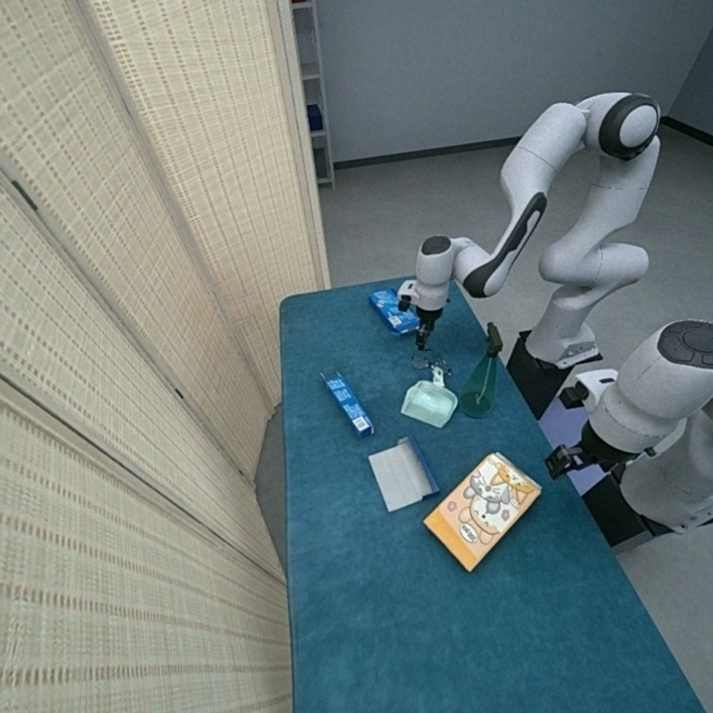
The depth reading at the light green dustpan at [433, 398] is 1107 mm.
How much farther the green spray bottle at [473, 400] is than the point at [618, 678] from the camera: 306 mm.
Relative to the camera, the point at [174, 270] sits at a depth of 1060 mm.
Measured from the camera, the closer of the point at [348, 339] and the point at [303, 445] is the point at [303, 445].
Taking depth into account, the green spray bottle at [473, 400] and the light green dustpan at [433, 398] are 148 mm apart.
